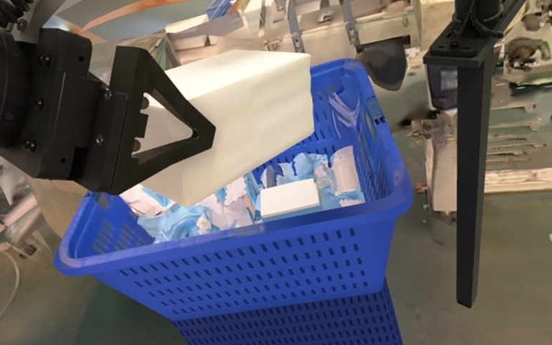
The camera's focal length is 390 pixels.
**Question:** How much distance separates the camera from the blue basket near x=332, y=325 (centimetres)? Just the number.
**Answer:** 98.3

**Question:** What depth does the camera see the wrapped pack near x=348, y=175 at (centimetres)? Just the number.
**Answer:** 97.1

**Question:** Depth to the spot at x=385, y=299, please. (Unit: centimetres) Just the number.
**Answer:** 92.1

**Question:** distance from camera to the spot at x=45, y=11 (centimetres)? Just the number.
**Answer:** 17.2

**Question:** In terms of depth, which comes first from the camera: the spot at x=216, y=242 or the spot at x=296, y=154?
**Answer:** spot at x=216, y=242

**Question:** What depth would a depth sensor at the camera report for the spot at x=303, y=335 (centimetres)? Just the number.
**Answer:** 101.7

